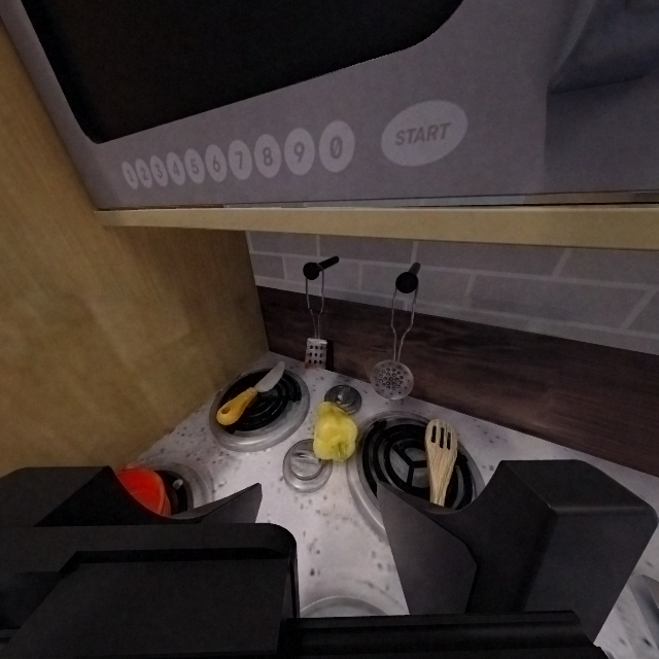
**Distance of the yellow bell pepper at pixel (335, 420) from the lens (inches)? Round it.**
8 inches

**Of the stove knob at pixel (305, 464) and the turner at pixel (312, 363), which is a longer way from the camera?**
The turner

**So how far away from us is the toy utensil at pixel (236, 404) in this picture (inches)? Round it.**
10 inches

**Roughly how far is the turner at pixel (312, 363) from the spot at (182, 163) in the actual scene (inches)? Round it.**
9 inches

